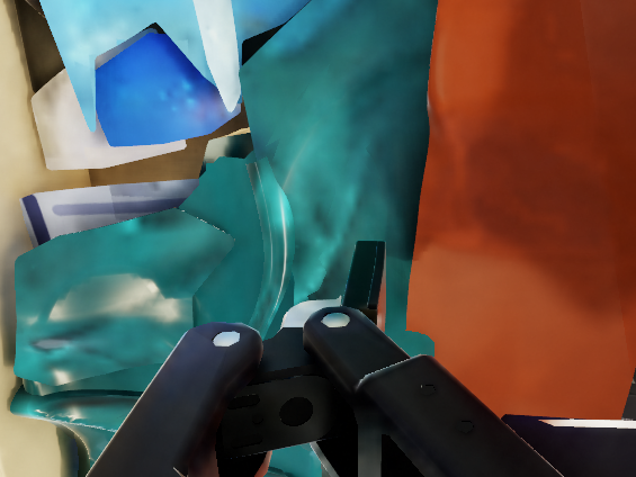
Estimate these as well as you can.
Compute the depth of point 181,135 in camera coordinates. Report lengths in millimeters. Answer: About 214 millimeters
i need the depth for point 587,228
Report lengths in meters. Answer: About 0.154 meters
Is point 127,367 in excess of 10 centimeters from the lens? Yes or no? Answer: Yes
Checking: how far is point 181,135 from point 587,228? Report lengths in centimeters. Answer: About 12.7 centimeters
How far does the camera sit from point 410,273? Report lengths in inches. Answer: About 7.1 inches
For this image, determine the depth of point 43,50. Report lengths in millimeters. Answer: About 220 millimeters
